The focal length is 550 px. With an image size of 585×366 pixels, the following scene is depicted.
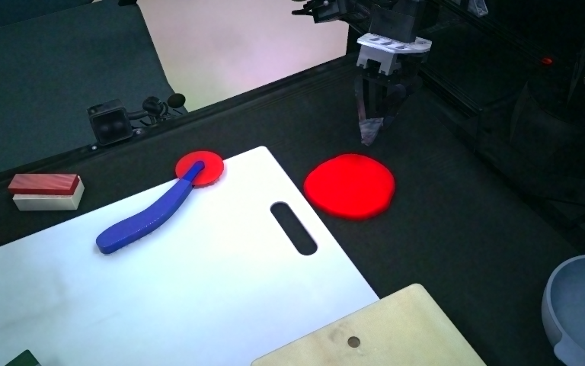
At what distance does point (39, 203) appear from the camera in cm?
63.6

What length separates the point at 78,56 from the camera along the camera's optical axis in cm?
117.4

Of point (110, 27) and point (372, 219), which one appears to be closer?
point (372, 219)

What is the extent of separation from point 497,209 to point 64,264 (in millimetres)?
482

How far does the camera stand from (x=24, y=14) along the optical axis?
1.315 m

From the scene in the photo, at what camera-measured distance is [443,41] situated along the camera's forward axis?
872mm

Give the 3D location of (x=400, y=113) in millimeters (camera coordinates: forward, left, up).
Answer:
(749, -148, 96)

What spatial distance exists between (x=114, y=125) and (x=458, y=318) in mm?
472

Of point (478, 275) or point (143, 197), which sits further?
point (143, 197)

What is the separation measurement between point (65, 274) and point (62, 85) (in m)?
0.643

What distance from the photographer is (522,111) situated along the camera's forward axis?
2.043 ft

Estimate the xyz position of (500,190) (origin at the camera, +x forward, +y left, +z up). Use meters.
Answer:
(0.643, -0.245, -0.009)

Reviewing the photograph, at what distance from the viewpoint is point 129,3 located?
4.373 ft

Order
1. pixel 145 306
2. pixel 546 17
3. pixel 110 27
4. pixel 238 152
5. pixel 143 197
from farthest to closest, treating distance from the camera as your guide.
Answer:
pixel 110 27 > pixel 546 17 > pixel 238 152 > pixel 143 197 > pixel 145 306

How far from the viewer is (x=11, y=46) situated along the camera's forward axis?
121.6cm

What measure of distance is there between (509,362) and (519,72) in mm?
472

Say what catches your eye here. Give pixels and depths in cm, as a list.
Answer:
- red slab (43, 188): 62.6 cm
- red dough (343, 175): 65.6 cm
- toy cutter (208, 165): 66.8 cm
- white block (55, 201): 63.3 cm

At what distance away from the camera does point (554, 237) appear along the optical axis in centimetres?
59.2
